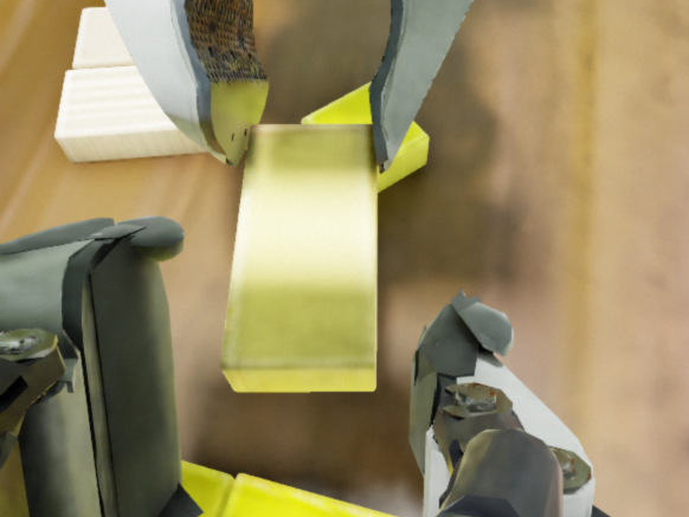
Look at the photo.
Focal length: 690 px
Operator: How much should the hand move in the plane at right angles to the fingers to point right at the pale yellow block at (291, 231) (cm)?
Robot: Left: 0.4 centimeters and up: 1.8 centimeters.
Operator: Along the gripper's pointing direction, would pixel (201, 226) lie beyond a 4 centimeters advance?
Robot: Yes.
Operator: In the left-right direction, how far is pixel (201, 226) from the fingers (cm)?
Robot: Left: 4.2 centimeters.
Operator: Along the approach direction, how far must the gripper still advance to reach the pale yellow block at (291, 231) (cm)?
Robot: 1.4 centimeters.
